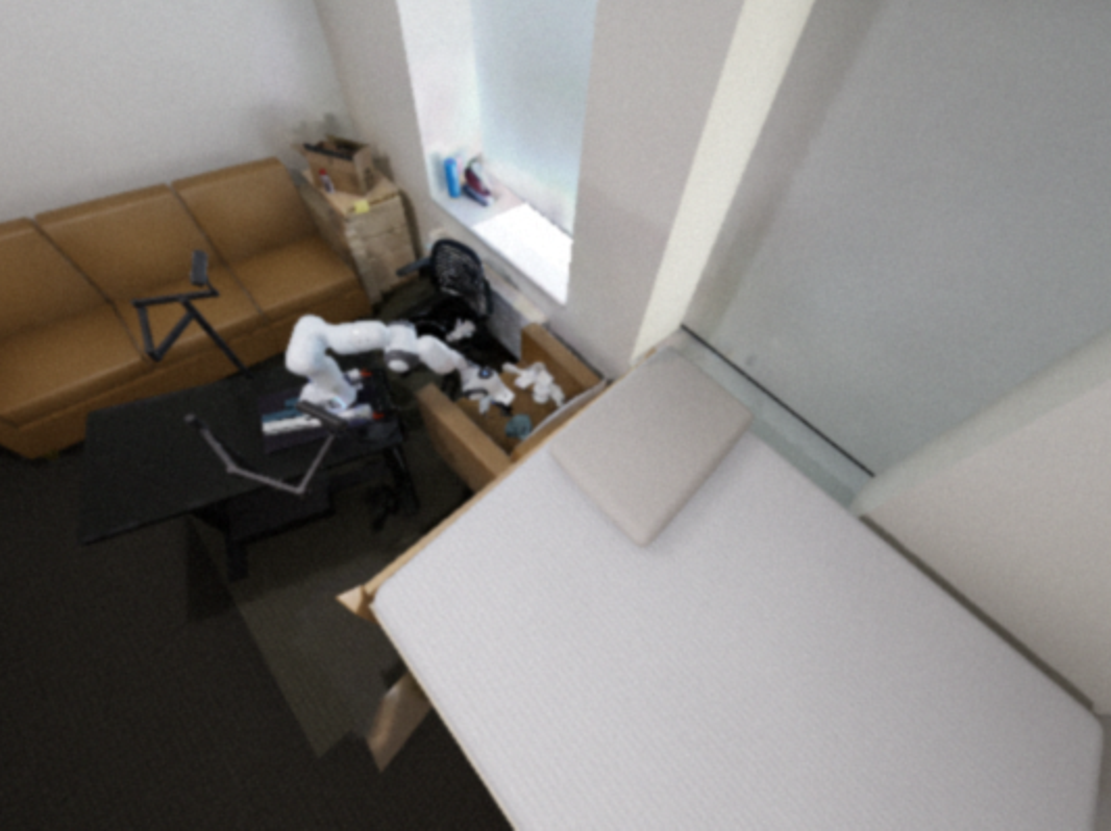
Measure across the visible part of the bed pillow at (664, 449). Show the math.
True size ≈ 45.8 cm
Endpoints: (606, 391), (702, 487)
Apparent size = √((702 - 606)² + (487 - 391)²) = 136 px
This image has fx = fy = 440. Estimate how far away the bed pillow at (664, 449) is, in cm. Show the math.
Distance from the camera = focal length · true size / apparent size = 440 · 45.8 / 136 = 148.2 cm
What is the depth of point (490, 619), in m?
1.169
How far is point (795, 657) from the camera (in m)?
1.217
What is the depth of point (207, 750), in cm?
181.8
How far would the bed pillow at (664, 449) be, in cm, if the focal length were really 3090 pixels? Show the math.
Distance from the camera = focal length · true size / apparent size = 3090 · 45.8 / 136 = 1040.6 cm
